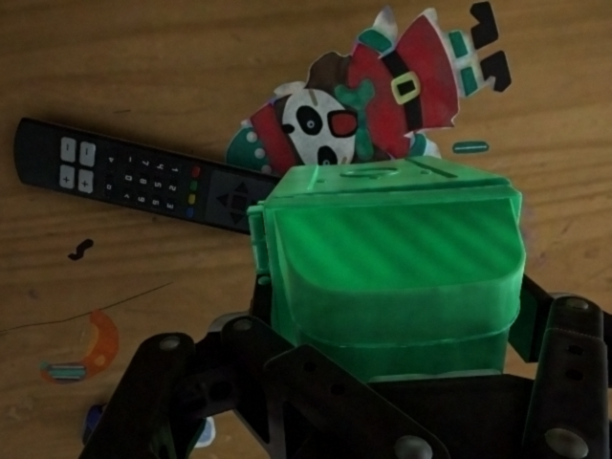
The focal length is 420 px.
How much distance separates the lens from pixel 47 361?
290 mm

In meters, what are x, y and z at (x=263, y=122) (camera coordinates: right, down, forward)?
(-0.024, -0.059, 0.236)

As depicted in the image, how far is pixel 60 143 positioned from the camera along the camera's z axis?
0.22 meters

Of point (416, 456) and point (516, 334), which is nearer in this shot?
point (416, 456)

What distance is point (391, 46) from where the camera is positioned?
0.22 meters

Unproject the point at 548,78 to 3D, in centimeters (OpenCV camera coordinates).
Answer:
(13.2, -8.2, 23.0)

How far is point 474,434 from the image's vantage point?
0.08m

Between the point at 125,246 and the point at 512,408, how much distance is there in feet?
0.77

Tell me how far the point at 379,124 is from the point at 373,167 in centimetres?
7.7

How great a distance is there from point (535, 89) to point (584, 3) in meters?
0.04

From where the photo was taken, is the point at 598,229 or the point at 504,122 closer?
the point at 504,122

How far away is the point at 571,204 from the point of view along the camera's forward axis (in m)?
0.26

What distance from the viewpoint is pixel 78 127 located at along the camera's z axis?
0.772ft

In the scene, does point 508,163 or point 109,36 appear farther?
point 508,163

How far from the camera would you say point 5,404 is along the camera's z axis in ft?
0.99

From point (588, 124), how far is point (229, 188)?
0.671 ft

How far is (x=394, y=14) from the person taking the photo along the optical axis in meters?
0.22
